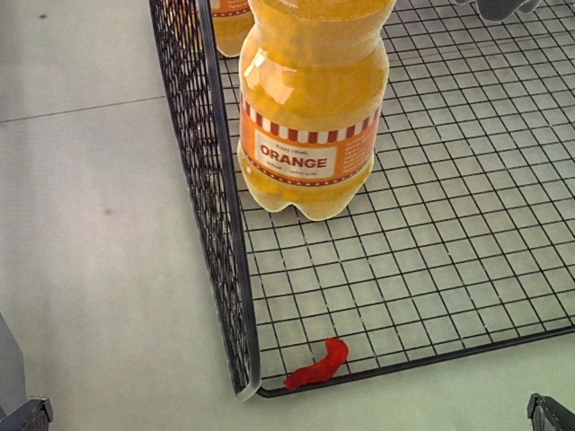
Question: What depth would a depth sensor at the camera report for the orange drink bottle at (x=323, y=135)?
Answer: about 0.274 metres

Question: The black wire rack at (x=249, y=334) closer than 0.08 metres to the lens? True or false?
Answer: false

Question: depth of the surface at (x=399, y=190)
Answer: about 0.346 metres

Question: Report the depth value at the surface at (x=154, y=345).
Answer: about 0.288 metres

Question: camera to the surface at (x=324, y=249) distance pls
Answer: about 0.322 metres

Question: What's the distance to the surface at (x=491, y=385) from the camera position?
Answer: about 0.283 metres

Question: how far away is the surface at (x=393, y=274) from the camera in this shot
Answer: about 0.315 metres

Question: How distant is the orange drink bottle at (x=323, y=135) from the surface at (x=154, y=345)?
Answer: about 0.112 metres

